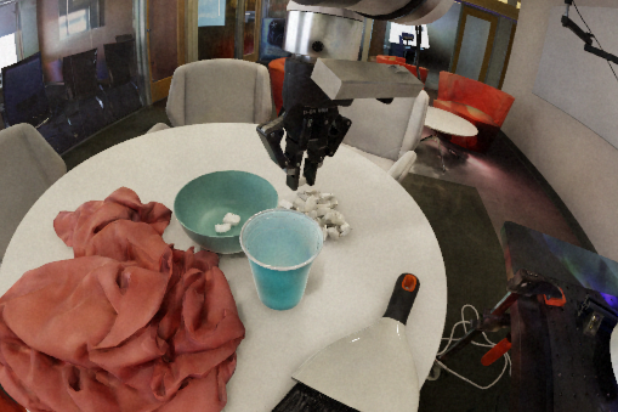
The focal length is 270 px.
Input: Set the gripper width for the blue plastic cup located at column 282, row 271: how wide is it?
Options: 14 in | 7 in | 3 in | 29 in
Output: 3 in
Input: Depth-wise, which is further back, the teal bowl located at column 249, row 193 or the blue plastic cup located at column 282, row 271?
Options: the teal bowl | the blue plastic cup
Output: the teal bowl
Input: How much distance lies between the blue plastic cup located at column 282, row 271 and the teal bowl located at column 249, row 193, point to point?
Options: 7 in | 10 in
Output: 10 in
